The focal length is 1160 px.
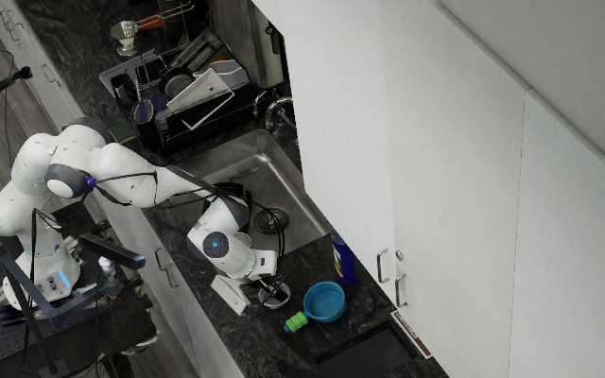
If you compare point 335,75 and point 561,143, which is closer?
point 561,143

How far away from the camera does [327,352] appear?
3136 millimetres

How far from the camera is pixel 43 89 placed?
472.3 centimetres

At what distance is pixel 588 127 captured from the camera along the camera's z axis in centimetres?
156.6

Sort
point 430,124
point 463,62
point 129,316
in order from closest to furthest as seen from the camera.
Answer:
point 463,62 → point 430,124 → point 129,316

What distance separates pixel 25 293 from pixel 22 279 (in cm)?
50.9

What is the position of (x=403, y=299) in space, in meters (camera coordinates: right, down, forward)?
(0.222, 0.243, 2.556)

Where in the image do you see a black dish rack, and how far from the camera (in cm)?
(223, 123), 371.5 cm

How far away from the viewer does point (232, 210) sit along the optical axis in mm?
2938

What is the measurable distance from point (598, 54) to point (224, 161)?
2.41 meters

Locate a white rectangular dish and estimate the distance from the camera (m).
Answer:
(185,95), 3.603 m

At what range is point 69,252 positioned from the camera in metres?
3.32

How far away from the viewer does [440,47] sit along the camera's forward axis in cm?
184.9

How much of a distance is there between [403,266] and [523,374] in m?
0.43

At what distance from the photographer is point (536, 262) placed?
6.103 feet

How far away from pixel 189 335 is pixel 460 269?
6.007 ft

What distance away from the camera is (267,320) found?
3.22 meters

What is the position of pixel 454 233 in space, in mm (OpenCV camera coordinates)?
(278, 82, 2126)

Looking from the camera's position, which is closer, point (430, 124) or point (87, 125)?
point (430, 124)
